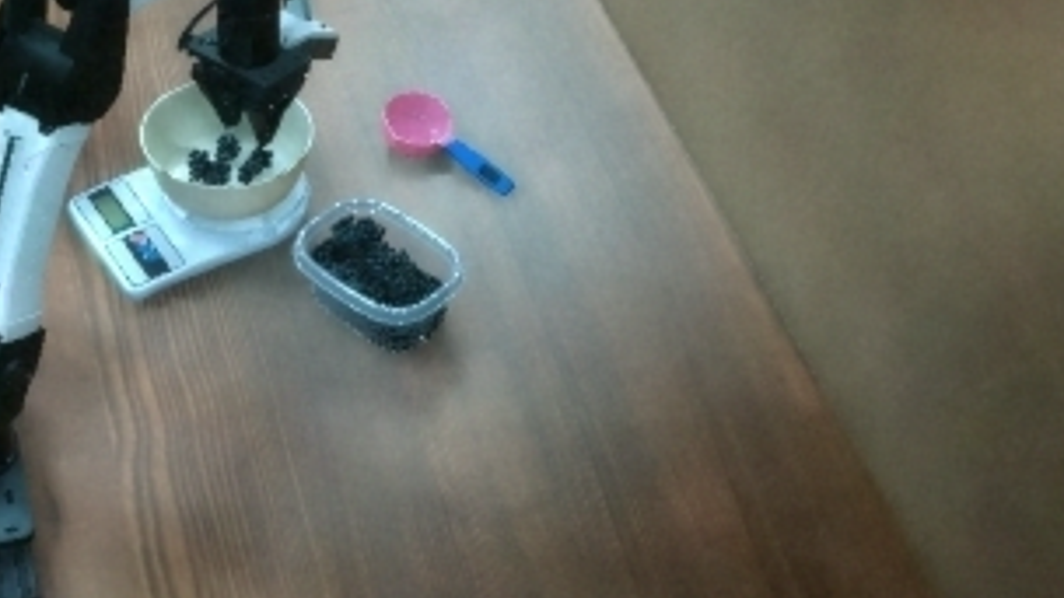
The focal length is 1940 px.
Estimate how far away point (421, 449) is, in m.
1.789
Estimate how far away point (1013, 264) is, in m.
1.545
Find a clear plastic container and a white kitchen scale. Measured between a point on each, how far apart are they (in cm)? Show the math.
Clear plastic container: pixel (449, 271), depth ≈ 188.5 cm
White kitchen scale: pixel (117, 218), depth ≈ 194.1 cm
Offset across the image ≈ 34.4 cm
Depth offset = 194.1 − 188.5 = 5.6 cm
Distance = √(offset across the image² + depth offset²) = √(34.4² + 5.6²) = 34.9 cm
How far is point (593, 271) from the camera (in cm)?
199.1
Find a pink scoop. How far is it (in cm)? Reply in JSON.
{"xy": [418, 127], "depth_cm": 211.2}
